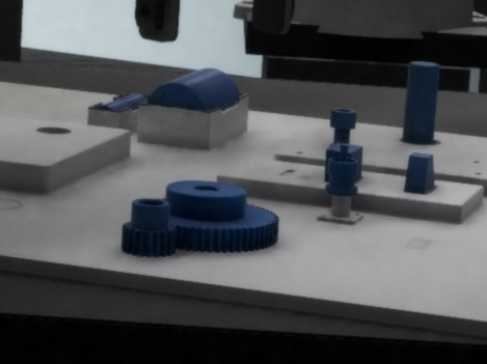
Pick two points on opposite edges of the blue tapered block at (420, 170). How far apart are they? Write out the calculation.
Actual size: about 2.0 cm
Endpoints: (418, 193), (423, 153)
Size in the image = sqrt((423 - 418)^2 + (193 - 153)^2) = 40 px
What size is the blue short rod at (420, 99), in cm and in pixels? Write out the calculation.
Actual size: about 4.2 cm
Endpoints: (417, 144), (424, 62)
Size in the image = sqrt((424 - 417)^2 + (144 - 62)^2) = 82 px
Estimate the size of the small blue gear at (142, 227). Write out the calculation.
Actual size: about 2.2 cm
Endpoints: (122, 226), (177, 229)
Size in the image = sqrt((177 - 122)^2 + (229 - 226)^2) = 55 px
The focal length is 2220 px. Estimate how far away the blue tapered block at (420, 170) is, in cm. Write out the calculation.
Depth = focal length * actual size / size in the image = 2220 * 2.0 / 40 = 111.0 cm
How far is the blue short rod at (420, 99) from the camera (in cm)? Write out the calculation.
Depth = focal length * actual size / size in the image = 2220 * 4.2 / 82 = 113.7 cm
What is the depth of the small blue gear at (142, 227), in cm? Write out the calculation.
Depth = focal length * actual size / size in the image = 2220 * 2.2 / 55 = 88.8 cm
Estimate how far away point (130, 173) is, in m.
1.06
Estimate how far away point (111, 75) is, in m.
1.39
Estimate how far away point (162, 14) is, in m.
1.12
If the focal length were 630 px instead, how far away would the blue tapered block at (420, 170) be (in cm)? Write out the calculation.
Depth = focal length * actual size / size in the image = 630 * 2.0 / 40 = 31.5 cm
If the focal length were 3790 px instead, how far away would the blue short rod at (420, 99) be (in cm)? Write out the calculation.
Depth = focal length * actual size / size in the image = 3790 * 4.2 / 82 = 194.1 cm
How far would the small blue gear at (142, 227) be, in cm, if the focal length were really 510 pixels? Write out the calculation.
Depth = focal length * actual size / size in the image = 510 * 2.2 / 55 = 20.4 cm
